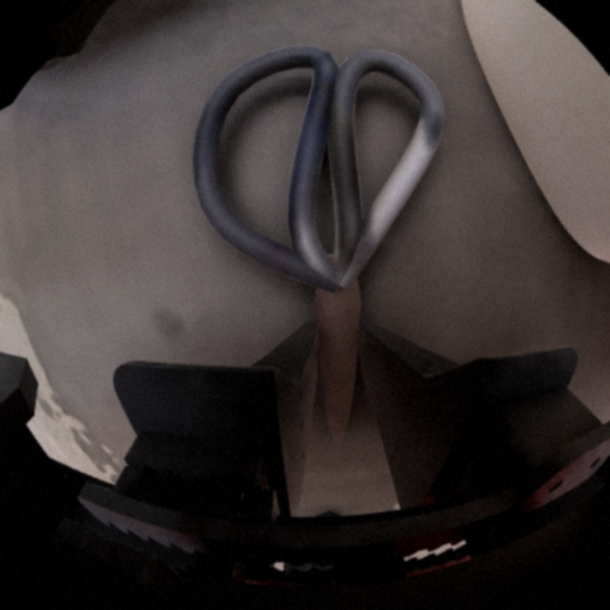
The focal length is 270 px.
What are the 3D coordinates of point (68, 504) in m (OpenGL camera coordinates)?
(-0.046, -0.039, -0.029)

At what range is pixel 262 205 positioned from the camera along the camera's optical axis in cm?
10.6

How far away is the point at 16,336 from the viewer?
129 mm

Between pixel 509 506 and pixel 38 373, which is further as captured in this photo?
pixel 38 373

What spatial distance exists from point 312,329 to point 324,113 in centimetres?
7.6

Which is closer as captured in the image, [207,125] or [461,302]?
[207,125]

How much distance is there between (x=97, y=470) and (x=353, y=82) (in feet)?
1.091

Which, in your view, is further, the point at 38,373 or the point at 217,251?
the point at 38,373

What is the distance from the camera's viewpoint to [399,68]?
70 mm

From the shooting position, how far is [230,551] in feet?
0.078

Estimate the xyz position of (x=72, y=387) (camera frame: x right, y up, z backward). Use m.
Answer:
(-0.167, -0.059, -0.141)

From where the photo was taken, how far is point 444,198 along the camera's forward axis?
104mm

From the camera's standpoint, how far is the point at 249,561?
1.52 inches

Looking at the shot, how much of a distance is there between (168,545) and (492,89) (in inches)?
7.44

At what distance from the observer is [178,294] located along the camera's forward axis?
11.9cm

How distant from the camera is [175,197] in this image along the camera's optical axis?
104 mm

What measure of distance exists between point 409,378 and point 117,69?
0.186 m
